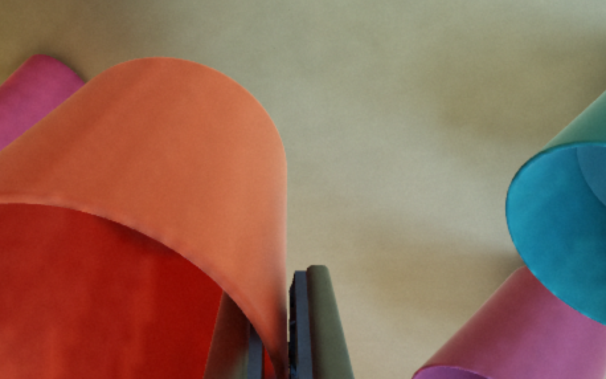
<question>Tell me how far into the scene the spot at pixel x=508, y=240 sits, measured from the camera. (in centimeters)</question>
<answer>42.2</answer>
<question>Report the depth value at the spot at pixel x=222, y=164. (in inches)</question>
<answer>6.4</answer>
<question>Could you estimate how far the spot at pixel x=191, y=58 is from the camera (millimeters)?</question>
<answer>481</answer>
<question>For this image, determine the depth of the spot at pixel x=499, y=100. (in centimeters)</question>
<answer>37.3</answer>
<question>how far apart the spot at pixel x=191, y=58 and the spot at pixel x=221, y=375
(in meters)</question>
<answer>0.369</answer>
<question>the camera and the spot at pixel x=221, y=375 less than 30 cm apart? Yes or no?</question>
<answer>yes</answer>
